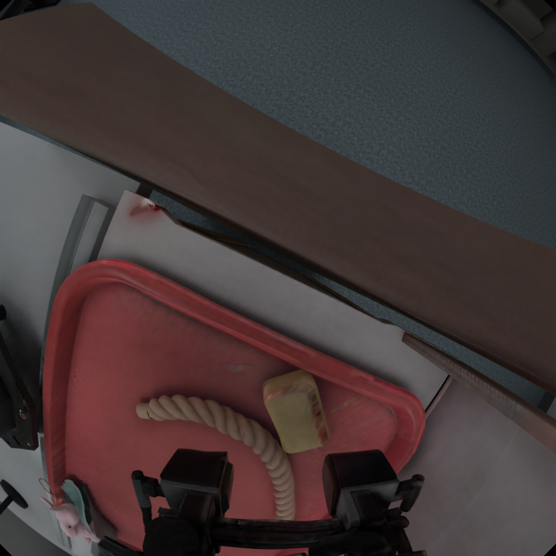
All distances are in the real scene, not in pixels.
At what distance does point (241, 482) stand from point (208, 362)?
12.0 centimetres

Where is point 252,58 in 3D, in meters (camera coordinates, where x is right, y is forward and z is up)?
(-0.105, 0.813, 0.890)

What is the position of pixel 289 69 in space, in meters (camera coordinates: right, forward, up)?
(0.046, 0.827, 0.827)

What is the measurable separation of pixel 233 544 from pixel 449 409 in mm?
199

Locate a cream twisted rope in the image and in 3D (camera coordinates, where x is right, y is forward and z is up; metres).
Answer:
(159,408), at (-0.078, 0.148, -0.086)

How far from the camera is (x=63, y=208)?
170 mm

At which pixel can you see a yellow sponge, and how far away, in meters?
(283,400), 0.135 meters

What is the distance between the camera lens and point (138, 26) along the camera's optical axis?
75.2cm

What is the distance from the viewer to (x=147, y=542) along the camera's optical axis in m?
0.04

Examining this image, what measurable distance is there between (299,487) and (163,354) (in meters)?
0.16

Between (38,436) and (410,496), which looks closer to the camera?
(410,496)

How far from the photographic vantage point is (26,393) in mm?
135

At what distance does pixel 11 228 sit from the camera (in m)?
0.17

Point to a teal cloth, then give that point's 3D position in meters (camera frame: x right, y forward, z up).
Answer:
(80, 496), at (-0.217, 0.161, -0.240)

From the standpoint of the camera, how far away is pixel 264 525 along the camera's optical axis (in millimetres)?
70

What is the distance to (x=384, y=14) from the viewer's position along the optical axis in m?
0.79

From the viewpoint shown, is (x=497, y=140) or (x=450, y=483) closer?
(x=450, y=483)

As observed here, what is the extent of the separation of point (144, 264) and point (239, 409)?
120mm

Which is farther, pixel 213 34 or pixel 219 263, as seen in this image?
pixel 213 34

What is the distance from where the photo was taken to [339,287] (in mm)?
925
